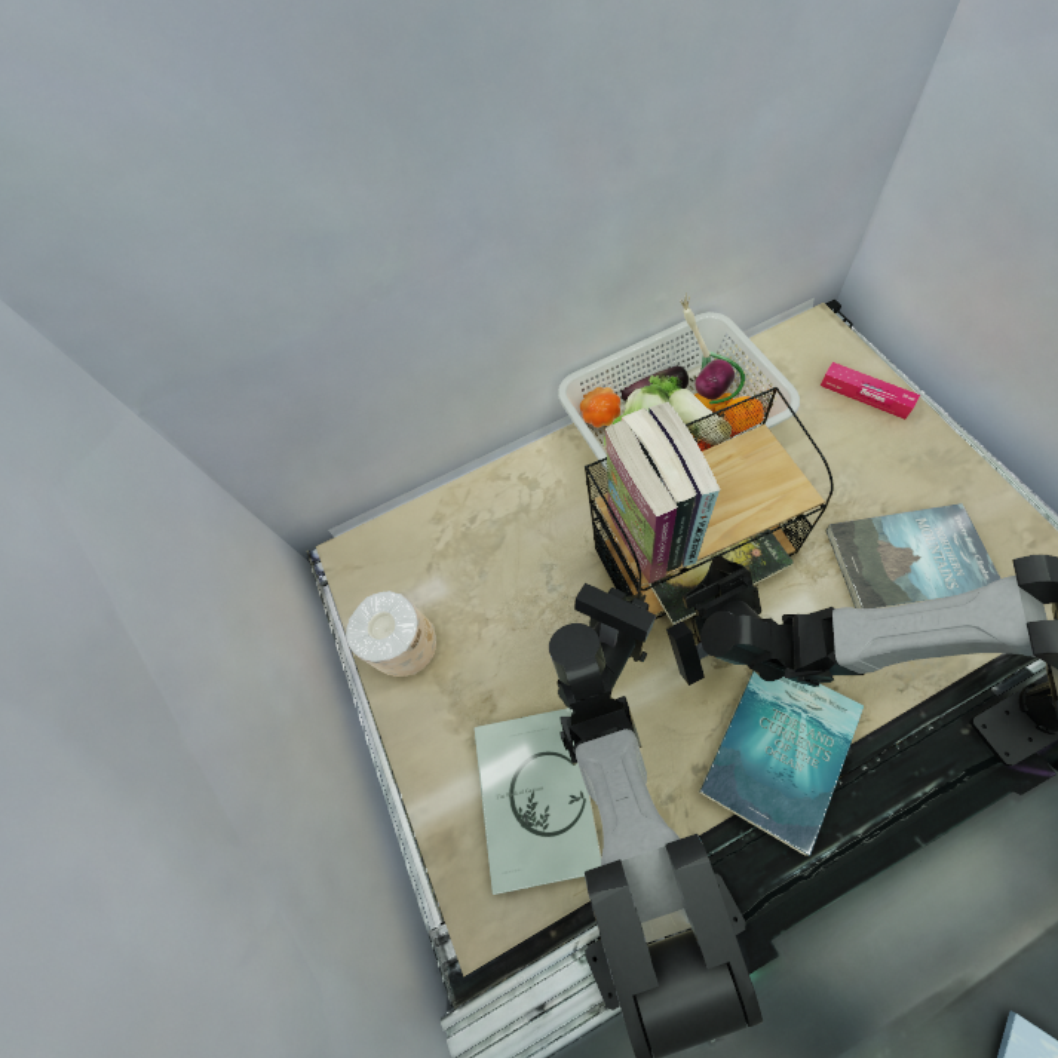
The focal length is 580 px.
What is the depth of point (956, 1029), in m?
0.677
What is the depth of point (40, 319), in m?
0.590
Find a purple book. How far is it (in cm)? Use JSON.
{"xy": [638, 490], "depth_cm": 63.1}
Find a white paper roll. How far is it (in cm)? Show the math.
Position in the image: (389, 631)
Edges: (360, 605), (422, 667)
Span in pixels = sqrt((422 - 360)^2 + (667 - 605)^2) = 88 px
Real span ≈ 13.9 cm
Distance from the camera = focal length * real span / span in pixels = 580 * 13.9 / 88 = 91.6 cm
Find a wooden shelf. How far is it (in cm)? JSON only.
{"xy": [744, 506], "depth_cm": 82.4}
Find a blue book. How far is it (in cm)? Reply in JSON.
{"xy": [756, 763], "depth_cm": 80.5}
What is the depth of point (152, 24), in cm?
46.7
